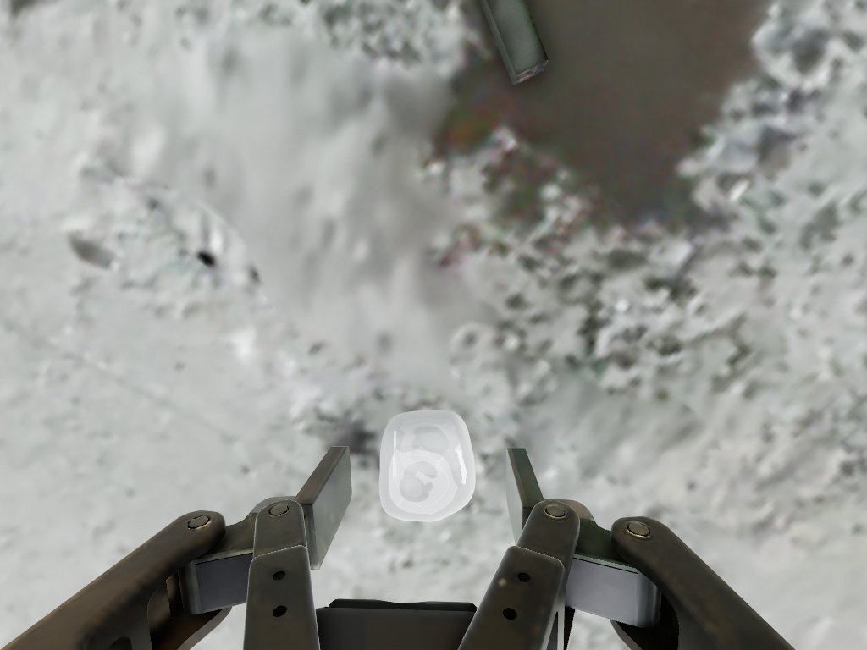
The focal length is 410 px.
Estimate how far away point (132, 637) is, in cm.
8.4
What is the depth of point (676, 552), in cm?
9.0
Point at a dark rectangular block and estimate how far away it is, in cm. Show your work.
Position in the image: (499, 17)
Endpoints: (496, 43), (535, 27)
Size in the image = √((535 − 496)² + (43 − 27)²) = 42 px
True size ≈ 1.3 cm
Distance = focal length × true size / size in the image = 410 × 1.3 / 42 = 12.7 cm
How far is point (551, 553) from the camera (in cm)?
9.0
